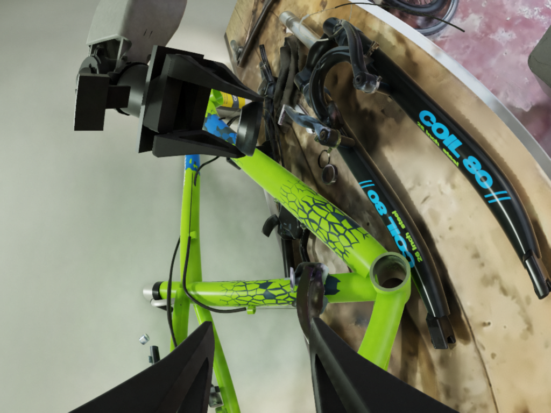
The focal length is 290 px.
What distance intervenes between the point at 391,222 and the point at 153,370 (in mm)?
287

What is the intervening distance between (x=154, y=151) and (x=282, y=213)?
326 mm

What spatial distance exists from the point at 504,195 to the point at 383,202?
0.142 m

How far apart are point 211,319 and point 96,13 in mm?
458

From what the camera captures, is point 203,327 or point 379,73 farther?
point 379,73

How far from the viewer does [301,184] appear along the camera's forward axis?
38.9 centimetres

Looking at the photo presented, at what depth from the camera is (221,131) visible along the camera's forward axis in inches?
20.97

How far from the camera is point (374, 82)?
10.59 inches

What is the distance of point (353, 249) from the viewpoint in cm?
30.0

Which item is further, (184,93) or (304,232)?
(304,232)

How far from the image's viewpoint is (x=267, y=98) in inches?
24.56

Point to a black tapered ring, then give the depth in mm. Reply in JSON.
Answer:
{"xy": [254, 122], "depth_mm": 208}

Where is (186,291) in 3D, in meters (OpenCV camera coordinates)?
(-0.121, 0.115, 0.364)

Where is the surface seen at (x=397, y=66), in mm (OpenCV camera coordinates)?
(144, -165, 289)

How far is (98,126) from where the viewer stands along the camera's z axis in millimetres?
185

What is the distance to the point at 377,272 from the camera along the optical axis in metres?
0.290

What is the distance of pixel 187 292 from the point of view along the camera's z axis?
1.189 feet

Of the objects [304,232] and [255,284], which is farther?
[304,232]
